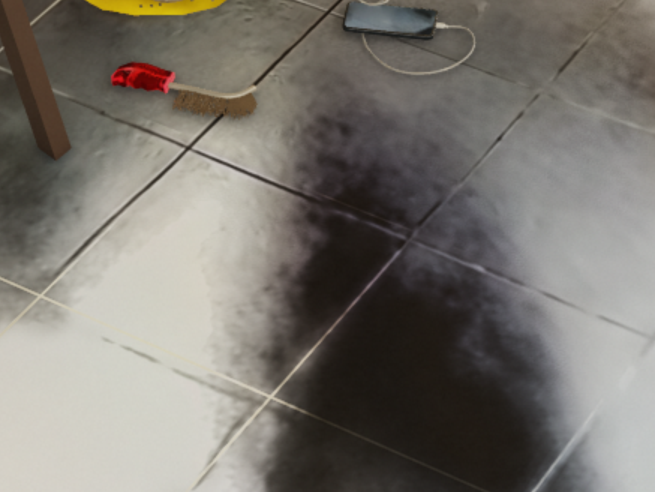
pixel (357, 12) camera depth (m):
4.42
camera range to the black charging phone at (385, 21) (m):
4.41
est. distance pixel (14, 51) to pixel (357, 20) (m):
0.67
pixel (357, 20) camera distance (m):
4.41
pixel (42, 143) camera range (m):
4.17
